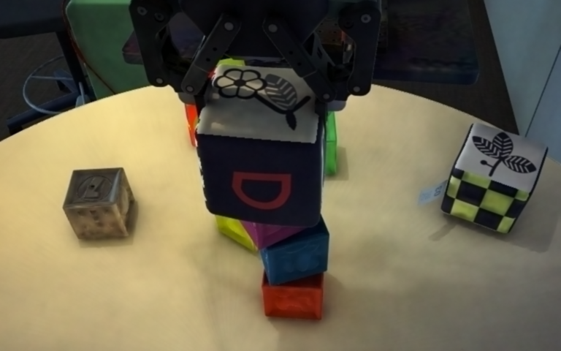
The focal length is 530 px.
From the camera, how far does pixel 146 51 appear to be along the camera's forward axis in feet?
1.05

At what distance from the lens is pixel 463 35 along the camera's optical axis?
920mm

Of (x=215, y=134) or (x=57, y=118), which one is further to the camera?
(x=57, y=118)

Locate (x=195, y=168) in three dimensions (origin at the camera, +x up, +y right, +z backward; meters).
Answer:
(0.009, -0.105, -0.658)

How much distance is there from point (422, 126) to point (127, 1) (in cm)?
85.1

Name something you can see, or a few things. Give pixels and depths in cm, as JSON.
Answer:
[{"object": "red cube", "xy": [303, 297], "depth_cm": 48.9}, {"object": "grey cube", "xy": [101, 205], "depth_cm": 54.9}, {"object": "patterned cube", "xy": [502, 194], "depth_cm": 52.5}]

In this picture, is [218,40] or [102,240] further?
[102,240]

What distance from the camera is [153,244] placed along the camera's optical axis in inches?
22.79

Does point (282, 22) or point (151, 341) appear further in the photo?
point (151, 341)

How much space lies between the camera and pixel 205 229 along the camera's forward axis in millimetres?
591

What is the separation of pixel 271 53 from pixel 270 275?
0.21 meters

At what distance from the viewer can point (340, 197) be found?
616 mm

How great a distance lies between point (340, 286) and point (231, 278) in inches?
4.34

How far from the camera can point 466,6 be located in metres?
0.99

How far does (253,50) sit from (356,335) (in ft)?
0.99

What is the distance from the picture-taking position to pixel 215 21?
30.3 centimetres

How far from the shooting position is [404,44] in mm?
907

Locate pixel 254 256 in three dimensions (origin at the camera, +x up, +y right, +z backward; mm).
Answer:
(-85, -27, -563)
